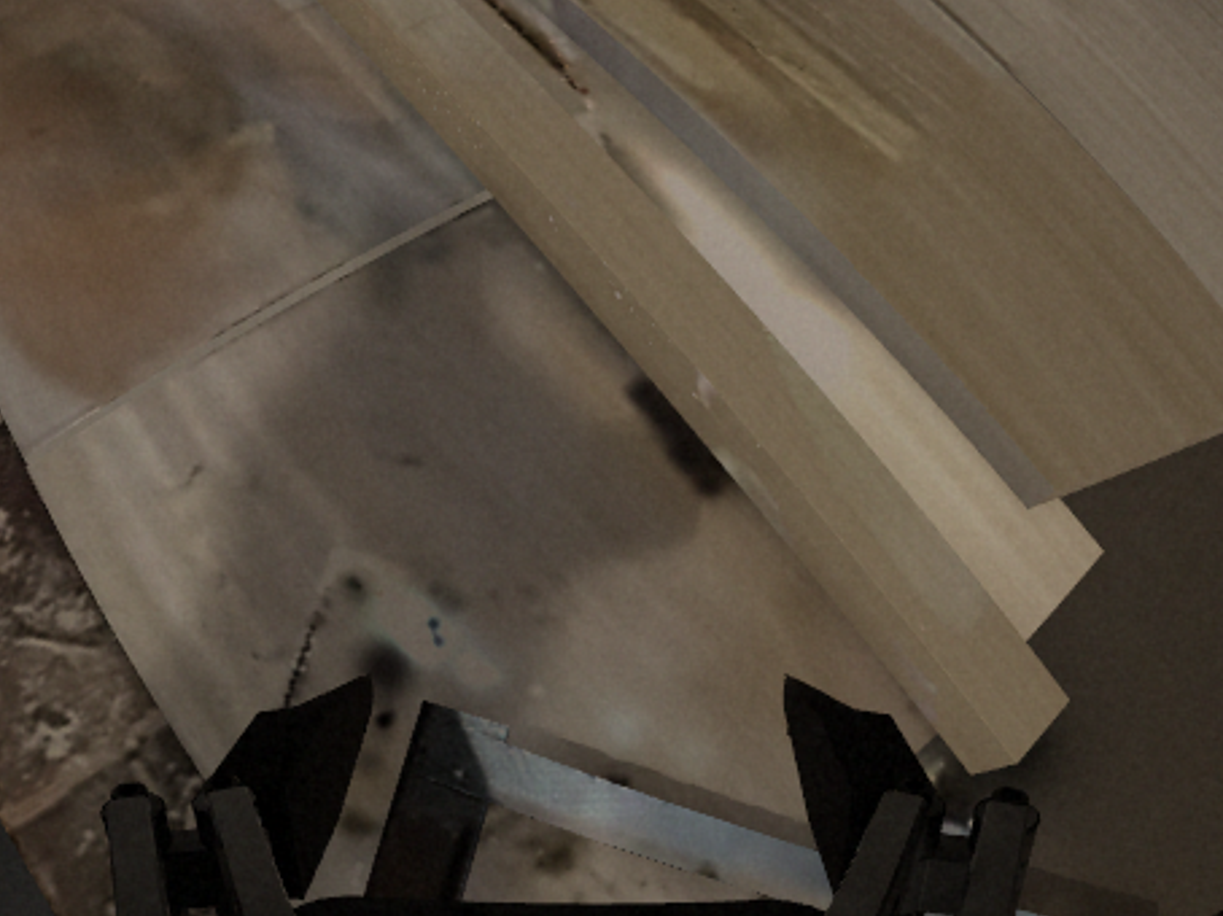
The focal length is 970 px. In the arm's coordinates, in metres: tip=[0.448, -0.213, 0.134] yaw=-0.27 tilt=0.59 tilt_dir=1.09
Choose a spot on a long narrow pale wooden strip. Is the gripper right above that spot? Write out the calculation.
Long narrow pale wooden strip: pixel (777, 470)
Spot straight below the gripper: (531, 729)
Error right in the image ≈ 0.081 m
Error up in the image ≈ 0.087 m
Image right, in the arm's axes = (cos(yaw), sin(yaw)) = (cos(-0.27), sin(-0.27)) = (0.964, -0.267)
Image up, in the arm's axes = (-sin(yaw), cos(yaw)) = (0.267, 0.964)
Move = error right × image right + error up × image up = 0.081 × (0.964, -0.267) + 0.087 × (0.267, 0.964) = (0.101, 0.062) m
Target = tip + move = (0.448, -0.213) + (0.101, 0.062) = (0.549, -0.151) m
Length of the move = √(0.101² + 0.062²) = 0.119 m
Lined up (within 0.02 m)? 0.119 ≥ 0.02, so no
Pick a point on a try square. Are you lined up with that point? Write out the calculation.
Try square: pixel (424, 817)
Spot straight below the gripper: (531, 729)
Error right in the image ≈ -0.033 m
Error up in the image ≈ -0.029 m
Image right, in the arm's axes = (cos(yaw), sin(yaw)) = (cos(-0.27), sin(-0.27)) = (0.964, -0.267)
Image up, in the arm's axes = (-sin(yaw), cos(yaw)) = (0.267, 0.964)
Move = error right × image right + error up × image up = -0.033 × (0.964, -0.267) + (-0.029) × (0.267, 0.964) = (-0.040, -0.019) m
Target = tip + move = (0.448, -0.213) + (-0.040, -0.019) = (0.408, -0.232) m
Length of the move = √((-0.040)² + (-0.019)²) = 0.044 m
Lined up (within 0.02 m)? 0.044 ≥ 0.02, so no
